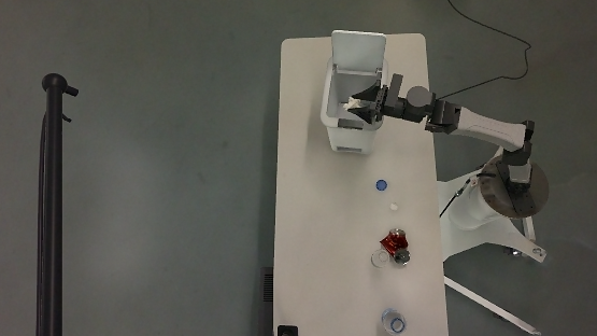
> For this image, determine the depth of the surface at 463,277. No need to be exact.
I'd estimate 2.1 m.
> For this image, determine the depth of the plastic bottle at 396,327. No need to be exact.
I'd estimate 1.4 m.
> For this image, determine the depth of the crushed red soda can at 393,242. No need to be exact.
I'd estimate 1.4 m.
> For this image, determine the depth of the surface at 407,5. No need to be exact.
I'd estimate 2.5 m.
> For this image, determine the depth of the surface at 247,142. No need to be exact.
I'd estimate 2.4 m.
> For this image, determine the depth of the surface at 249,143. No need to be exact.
I'd estimate 2.4 m.
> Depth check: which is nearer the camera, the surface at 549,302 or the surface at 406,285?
The nearer one is the surface at 406,285.
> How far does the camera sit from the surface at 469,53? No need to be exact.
Its depth is about 2.4 m.
